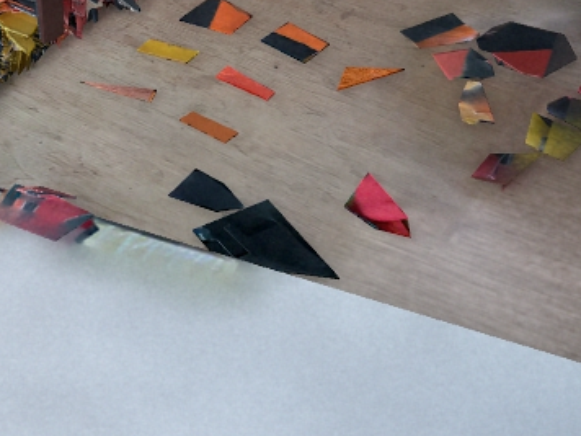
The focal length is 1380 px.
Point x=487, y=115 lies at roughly 121 cm from the camera.
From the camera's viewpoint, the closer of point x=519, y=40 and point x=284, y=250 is point x=284, y=250.
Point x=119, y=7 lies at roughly 133 cm from the camera.
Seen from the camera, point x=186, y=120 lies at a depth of 120 cm.
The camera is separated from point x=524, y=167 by 116 cm.
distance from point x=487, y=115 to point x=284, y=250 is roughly 25 cm
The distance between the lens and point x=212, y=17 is 132 cm.
